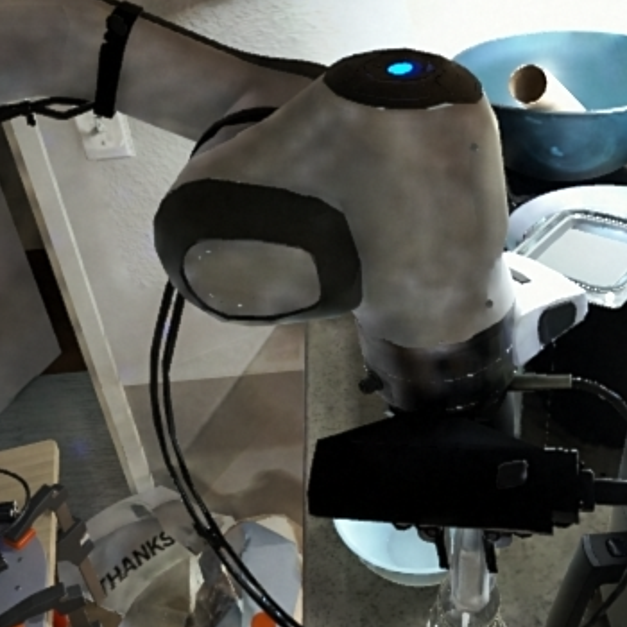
(1) How much farther away does pixel column 276, row 334 sit than the cardboard tube at column 540, row 85?
Solution: Around 514 mm, I think.
(2) What's the distance from my viewpoint to the clear rectangular container at column 615, row 267?
Solution: It's 794 mm away.
(3) Depth reading at pixel column 584, row 602?
Solution: Depth: 710 mm.
(4) How much distance separates the camera from pixel column 142, row 140?
Solution: Looks like 1216 mm.
